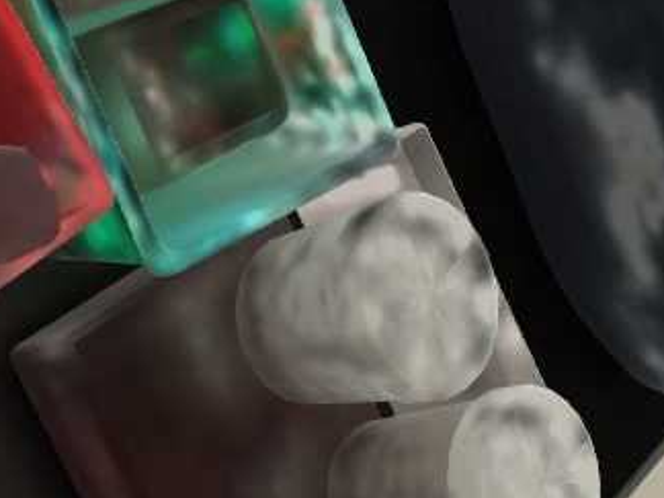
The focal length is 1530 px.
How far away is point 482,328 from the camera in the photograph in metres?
0.385

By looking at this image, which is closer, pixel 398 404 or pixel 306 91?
pixel 306 91

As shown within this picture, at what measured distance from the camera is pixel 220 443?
386 millimetres

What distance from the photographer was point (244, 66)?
1.272ft

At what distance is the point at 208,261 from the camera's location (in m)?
0.392

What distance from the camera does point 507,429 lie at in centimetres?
37.2

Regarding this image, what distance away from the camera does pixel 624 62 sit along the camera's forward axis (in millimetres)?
796

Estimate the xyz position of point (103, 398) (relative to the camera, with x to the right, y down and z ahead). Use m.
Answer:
(-0.053, 0.035, 0.364)

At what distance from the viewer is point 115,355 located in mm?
368

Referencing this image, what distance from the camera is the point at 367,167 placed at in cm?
39.3

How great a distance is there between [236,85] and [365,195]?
0.062 meters

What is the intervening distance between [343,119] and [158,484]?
0.106 metres

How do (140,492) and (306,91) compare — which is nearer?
(140,492)

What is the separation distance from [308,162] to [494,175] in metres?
0.505

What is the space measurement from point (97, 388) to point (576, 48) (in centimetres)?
50.3

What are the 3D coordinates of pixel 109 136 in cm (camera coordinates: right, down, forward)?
(-4.9, -2.5, 34.1)

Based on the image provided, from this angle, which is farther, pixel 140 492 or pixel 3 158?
pixel 140 492
